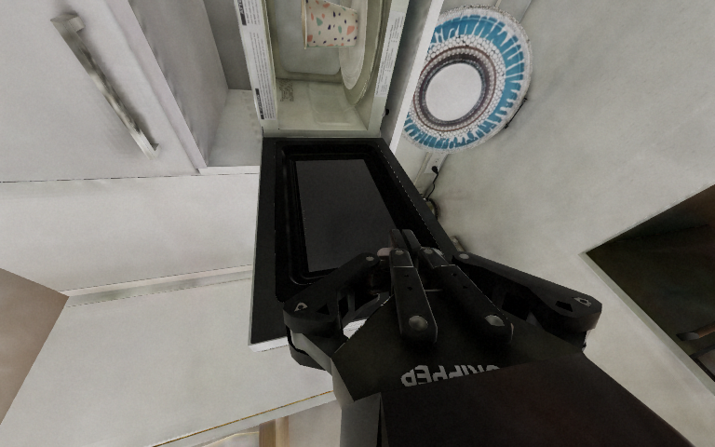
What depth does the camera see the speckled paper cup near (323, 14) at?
0.423 metres.
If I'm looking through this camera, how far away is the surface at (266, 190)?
0.329 metres.
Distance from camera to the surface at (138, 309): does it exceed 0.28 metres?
Yes.
